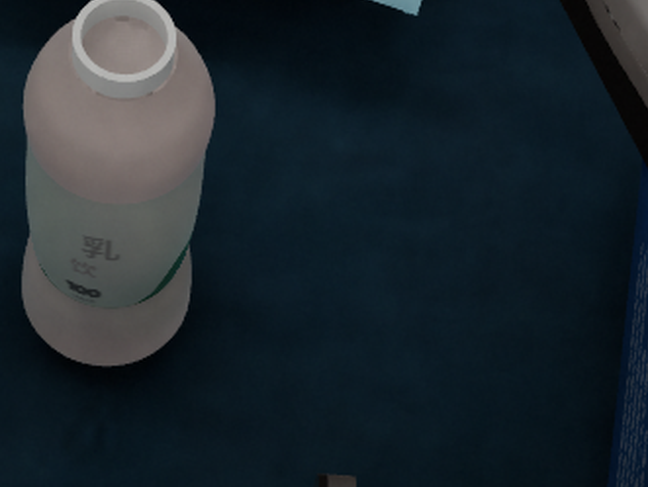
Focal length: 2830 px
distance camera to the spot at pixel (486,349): 62.9 cm.
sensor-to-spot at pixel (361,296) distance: 63.1 cm.
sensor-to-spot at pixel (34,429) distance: 61.0 cm.
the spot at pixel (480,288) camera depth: 63.5 cm.
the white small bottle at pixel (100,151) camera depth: 52.7 cm.
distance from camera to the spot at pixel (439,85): 65.7 cm.
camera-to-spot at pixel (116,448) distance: 61.0 cm.
